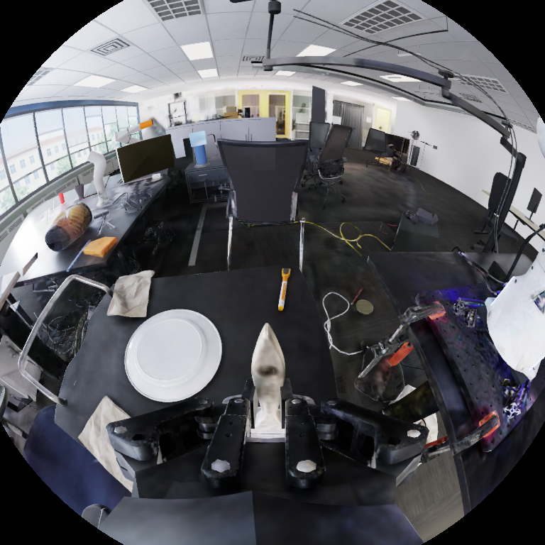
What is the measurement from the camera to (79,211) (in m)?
0.944

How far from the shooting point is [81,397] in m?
0.227

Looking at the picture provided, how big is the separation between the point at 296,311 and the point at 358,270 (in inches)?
52.98

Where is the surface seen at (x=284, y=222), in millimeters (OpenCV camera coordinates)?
(72, -308, 1290)

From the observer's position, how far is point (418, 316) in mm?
265

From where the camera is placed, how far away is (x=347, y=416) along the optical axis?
3.15 inches

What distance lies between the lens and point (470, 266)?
408mm

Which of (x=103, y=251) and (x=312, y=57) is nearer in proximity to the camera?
(x=312, y=57)

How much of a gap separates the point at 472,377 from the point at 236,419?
0.343 meters

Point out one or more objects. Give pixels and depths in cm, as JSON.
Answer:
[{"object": "office chair", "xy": [270, 191], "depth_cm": 109.3}, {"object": "white plate", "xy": [179, 356], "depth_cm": 31.1}, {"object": "dark grey box", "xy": [416, 238], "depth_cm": 153.6}, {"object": "beige paper napkin", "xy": [133, 298], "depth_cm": 41.3}, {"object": "brown black cylinder", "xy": [79, 213], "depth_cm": 94.2}]

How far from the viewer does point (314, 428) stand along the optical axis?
6.6cm

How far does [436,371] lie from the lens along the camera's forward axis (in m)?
0.221

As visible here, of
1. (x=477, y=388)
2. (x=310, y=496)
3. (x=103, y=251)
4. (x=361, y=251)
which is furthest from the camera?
(x=361, y=251)

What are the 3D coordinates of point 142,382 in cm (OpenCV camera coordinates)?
(-21.3, 18.0, 27.2)

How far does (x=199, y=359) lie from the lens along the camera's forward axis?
312 millimetres

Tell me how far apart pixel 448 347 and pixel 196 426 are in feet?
1.127

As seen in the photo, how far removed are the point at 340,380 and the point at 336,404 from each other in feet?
3.102

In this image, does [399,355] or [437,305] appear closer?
[437,305]
